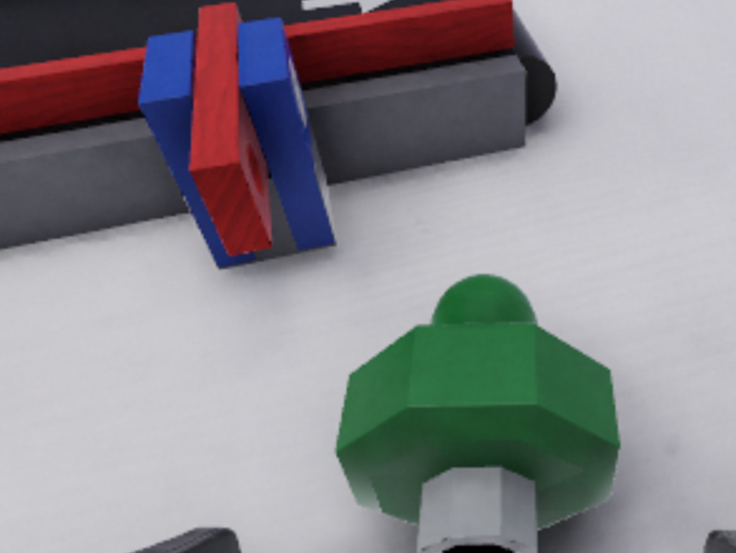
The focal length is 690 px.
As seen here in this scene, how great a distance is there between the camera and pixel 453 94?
0.212 meters

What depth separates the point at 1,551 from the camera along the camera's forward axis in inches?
6.58

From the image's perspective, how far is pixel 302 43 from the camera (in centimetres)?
20.9

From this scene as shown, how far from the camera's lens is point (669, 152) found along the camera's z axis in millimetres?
217

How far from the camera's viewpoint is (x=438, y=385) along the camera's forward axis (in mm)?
113

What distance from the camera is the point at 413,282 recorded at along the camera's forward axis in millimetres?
197

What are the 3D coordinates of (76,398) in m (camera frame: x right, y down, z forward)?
(-0.069, 0.030, 0.192)

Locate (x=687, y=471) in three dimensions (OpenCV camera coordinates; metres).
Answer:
(0.071, 0.044, 0.144)

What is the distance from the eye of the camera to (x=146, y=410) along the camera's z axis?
18.5 cm

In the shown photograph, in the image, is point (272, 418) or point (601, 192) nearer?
point (272, 418)

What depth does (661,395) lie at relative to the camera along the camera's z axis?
0.517ft

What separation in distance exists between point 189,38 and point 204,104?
3.1 centimetres

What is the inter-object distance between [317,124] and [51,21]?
12.0cm

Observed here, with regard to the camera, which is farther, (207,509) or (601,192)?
(601,192)

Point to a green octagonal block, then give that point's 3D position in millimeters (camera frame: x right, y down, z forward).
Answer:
[496,431], at (21, 25, 110)

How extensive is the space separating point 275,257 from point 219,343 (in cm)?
3.0

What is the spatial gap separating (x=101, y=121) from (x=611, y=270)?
0.155m
